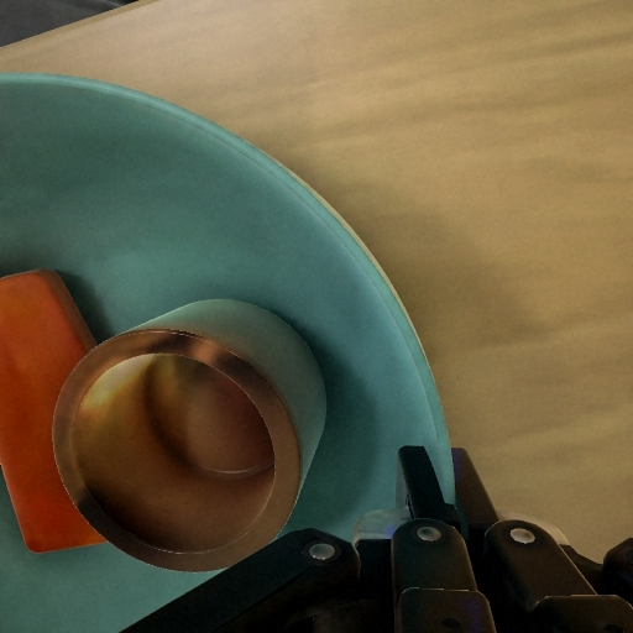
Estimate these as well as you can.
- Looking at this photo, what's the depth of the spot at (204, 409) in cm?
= 21.0
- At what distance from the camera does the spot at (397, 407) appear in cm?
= 18.6
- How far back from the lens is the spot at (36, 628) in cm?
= 21.5
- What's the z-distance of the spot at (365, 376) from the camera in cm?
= 19.8
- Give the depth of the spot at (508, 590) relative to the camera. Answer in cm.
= 11.2
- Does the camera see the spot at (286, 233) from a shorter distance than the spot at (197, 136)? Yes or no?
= no
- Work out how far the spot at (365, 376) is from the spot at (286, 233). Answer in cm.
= 4.4
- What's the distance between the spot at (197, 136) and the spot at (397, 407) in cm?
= 8.2
